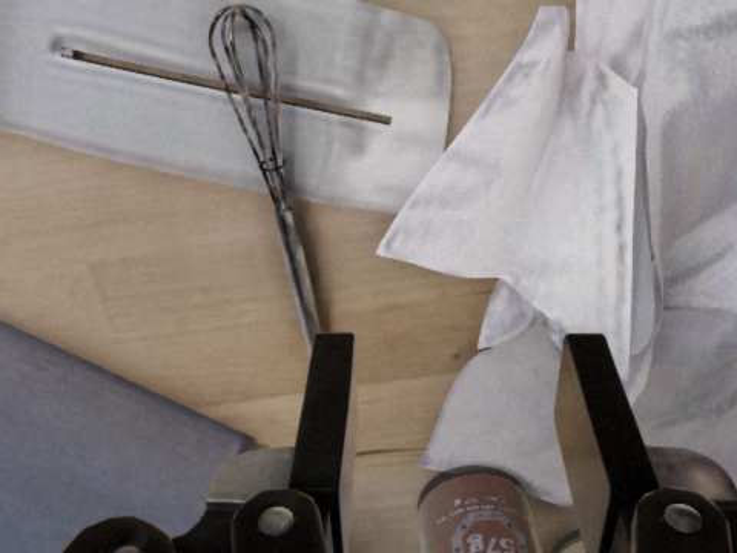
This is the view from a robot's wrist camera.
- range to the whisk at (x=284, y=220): 25cm
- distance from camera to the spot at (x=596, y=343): 13cm
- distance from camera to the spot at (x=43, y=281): 27cm
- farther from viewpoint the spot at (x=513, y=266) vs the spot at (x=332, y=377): the spot at (x=513, y=266)
